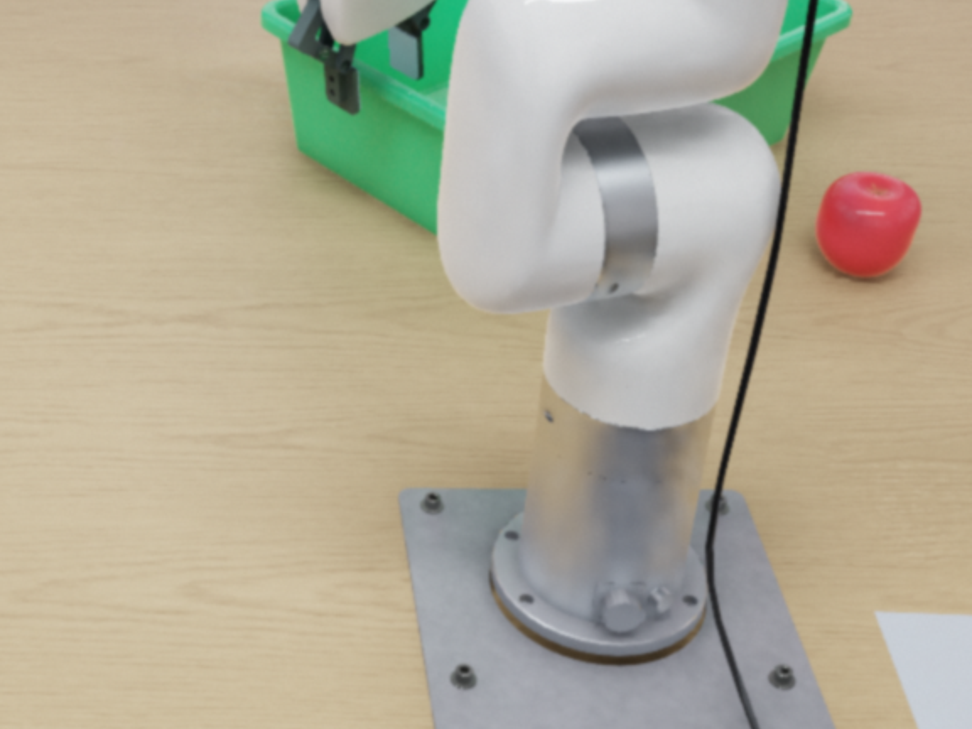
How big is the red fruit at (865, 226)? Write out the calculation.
Real size ≈ 8.0 cm
Edge pixels: (849, 275), (883, 174)
Size in the image = √((883 - 849)² + (275 - 174)²) = 107 px
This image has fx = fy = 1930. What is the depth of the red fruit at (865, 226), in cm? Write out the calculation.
Depth = focal length × real size / size in the image = 1930 × 8.0 / 107 = 144.3 cm
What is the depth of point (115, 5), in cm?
182.7
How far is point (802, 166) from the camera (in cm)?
159.7
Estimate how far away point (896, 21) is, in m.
1.843
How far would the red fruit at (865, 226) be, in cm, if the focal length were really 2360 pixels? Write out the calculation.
Depth = focal length × real size / size in the image = 2360 × 8.0 / 107 = 176.4 cm
